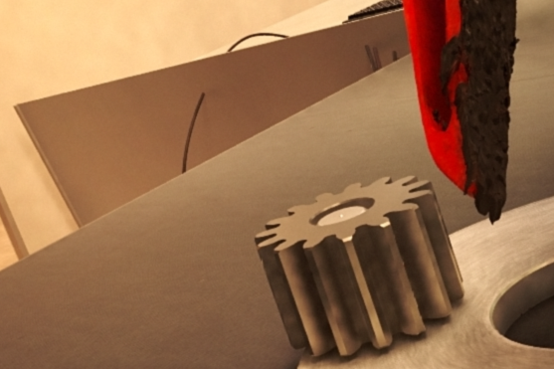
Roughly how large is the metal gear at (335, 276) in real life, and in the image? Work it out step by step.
Physical span ≈ 4.1 cm
Edges: (273, 297), (449, 238)
Span in pixels = √((449 - 273)² + (297 - 238)²) = 186 px
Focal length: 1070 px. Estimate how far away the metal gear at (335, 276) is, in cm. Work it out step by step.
Depth = focal length · physical span / span in pixels = 1070 · 4.1 / 186 = 23.6 cm
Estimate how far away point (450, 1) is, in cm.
17.4
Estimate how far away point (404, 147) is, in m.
0.428
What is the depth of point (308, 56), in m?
1.677
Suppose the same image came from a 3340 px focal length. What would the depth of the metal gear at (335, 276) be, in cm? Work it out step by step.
Depth = focal length · physical span / span in pixels = 3340 · 4.1 / 186 = 73.6 cm
